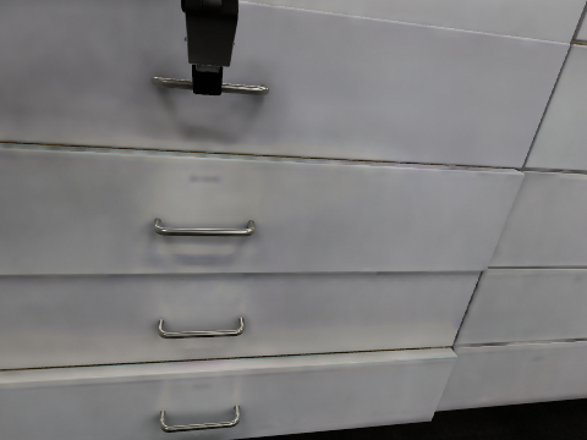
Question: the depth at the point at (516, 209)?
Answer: 51.2 centimetres.

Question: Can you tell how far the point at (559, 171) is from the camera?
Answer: 50.8 centimetres.

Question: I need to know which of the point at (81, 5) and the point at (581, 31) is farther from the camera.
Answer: The point at (581, 31).

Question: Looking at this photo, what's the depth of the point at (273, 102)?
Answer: 37.8 centimetres.

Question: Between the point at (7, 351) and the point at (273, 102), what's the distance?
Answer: 42.8 centimetres.

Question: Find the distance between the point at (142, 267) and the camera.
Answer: 41.4 centimetres.

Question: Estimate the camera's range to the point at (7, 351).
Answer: 42.9 centimetres.

